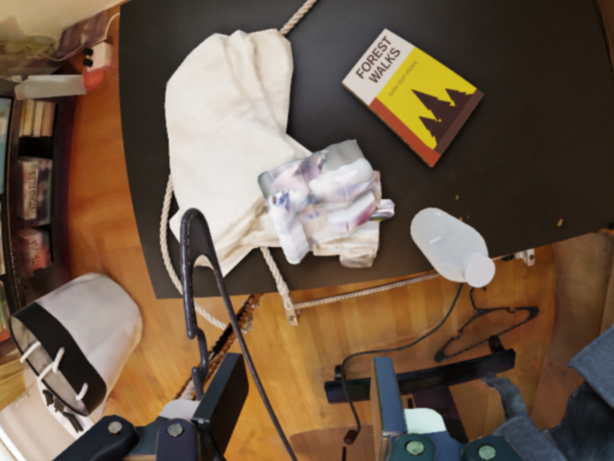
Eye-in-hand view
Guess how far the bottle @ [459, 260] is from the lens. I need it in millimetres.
271 millimetres, roughly.
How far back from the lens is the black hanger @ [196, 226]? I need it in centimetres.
Its depth is about 26.4 centimetres.
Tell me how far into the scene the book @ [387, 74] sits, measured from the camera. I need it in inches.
About 15.3 inches from the camera.
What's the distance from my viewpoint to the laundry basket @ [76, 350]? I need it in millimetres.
It's 766 millimetres away.
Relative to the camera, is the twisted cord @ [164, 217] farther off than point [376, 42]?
Yes
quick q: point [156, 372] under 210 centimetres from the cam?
Yes
